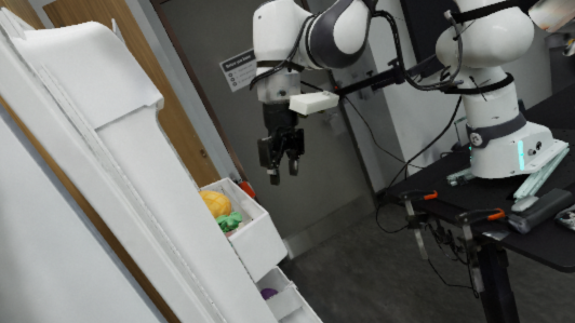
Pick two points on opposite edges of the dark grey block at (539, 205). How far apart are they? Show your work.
True span ≈ 14.9 cm
Endpoints: (508, 227), (563, 190)
Span in pixels = √((563 − 508)² + (227 − 190)²) = 66 px
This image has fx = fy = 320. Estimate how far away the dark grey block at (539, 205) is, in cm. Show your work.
Depth = focal length × true span ÷ span in pixels = 320 × 14.9 ÷ 66 = 72.2 cm
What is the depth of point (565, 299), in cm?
154.0
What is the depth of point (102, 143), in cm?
42.5
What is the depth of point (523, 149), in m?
0.805
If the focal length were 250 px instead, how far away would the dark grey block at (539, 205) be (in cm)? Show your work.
Depth = focal length × true span ÷ span in pixels = 250 × 14.9 ÷ 66 = 56.4 cm
